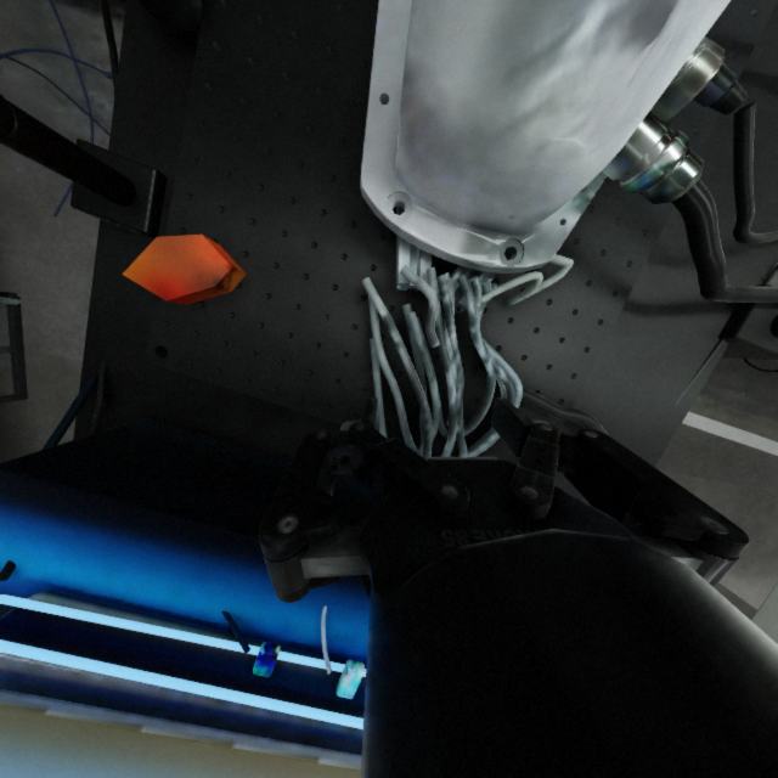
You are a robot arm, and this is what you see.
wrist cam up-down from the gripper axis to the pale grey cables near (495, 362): Up by 2.4 centimeters.
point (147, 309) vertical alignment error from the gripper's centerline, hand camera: Up by 6.2 centimeters.
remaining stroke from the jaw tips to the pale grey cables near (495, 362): 2.7 centimeters.
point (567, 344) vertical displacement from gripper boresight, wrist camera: Up by 3.3 centimeters.
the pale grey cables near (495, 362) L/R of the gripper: Right.
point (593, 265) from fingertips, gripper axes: Right by 14.2 centimeters, up by 9.7 centimeters and forward by 6.7 centimeters.
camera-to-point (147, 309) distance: 21.5 centimeters.
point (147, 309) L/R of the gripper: Left.
